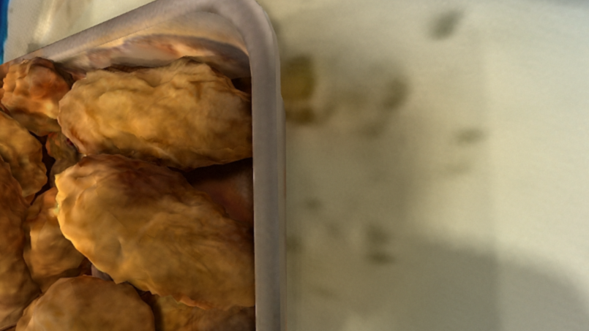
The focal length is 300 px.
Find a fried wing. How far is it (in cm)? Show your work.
Pixel: (173, 250)
Edges: (139, 289), (175, 171)
Apparent size = √((175 − 139)² + (289 − 171)²) = 123 px
True size ≈ 4.8 cm
Depth = focal length × true size ÷ apparent size = 300 × 4.8 ÷ 123 = 11.7 cm
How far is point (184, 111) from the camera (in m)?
0.126
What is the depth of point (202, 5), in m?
0.107
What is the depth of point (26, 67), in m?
0.152
